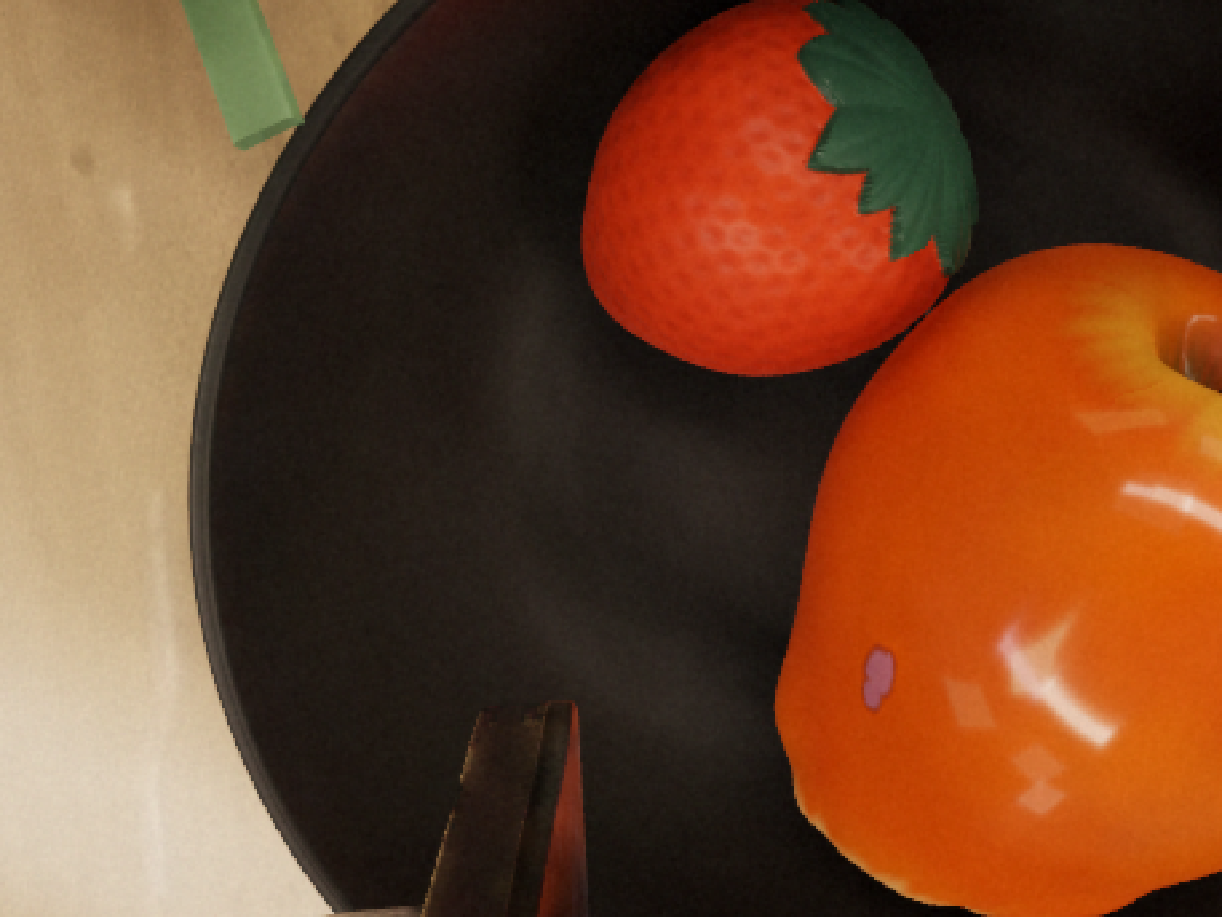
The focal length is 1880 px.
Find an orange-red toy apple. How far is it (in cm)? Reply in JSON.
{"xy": [1111, 659], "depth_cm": 20.5}
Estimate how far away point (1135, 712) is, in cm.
20.6
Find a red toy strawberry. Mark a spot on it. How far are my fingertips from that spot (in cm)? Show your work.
Where the fingertips would meet: at (1073, 738), depth ≈ 16.1 cm
Red toy strawberry: at (795, 124), depth ≈ 21.6 cm
Ahead = object depth - fingertip depth = 21.6 - 16.1 = 5.5 cm
Right of the fingertips ≈ -2.4 cm
Down from the fingertips ≈ -6.3 cm
Straight-line distance = sqrt(ahead^2 + right^2 + down^2) = sqrt(5.5^2 + (-2.4)^2 + (-6.3)^2) = 8.7 cm
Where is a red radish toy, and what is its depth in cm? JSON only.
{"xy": [236, 14], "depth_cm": 16.1}
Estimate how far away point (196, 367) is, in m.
0.269
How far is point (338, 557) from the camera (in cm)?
24.2
